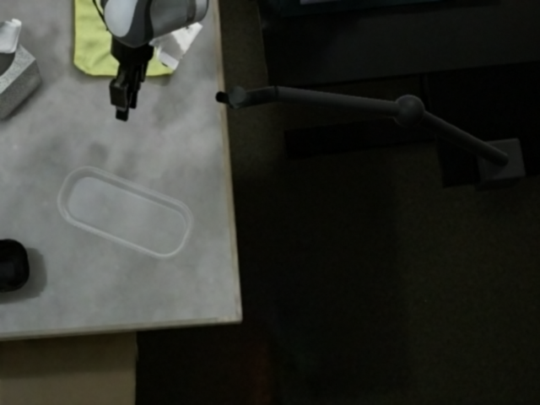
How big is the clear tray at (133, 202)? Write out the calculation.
Physical span ~ 25.4 cm
Opposite edges: (61, 187), (189, 238)
Apparent span = sqrt((189 - 61)**2 + (238 - 187)**2) = 138 px
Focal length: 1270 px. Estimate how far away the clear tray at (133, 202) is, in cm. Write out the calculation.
Depth = focal length * physical span / apparent span = 1270 * 25.4 / 138 = 233.8 cm
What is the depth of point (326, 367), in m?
3.090
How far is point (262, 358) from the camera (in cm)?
308.3
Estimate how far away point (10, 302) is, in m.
2.316
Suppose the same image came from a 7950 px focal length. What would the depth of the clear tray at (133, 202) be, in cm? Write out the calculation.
Depth = focal length * physical span / apparent span = 7950 * 25.4 / 138 = 1463.3 cm
